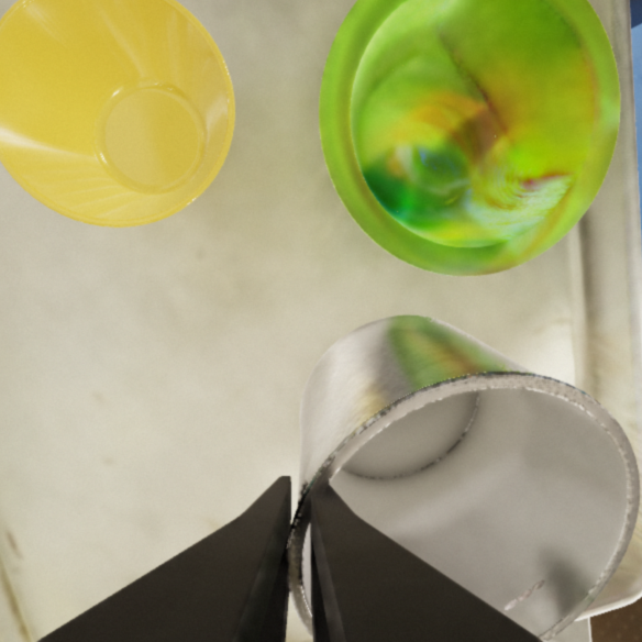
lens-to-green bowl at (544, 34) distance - 19.4cm
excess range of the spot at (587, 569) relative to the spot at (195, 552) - 6.0cm
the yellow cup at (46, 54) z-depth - 16.2cm
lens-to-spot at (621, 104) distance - 23.5cm
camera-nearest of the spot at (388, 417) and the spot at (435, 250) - the spot at (388, 417)
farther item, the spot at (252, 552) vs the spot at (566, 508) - the spot at (566, 508)
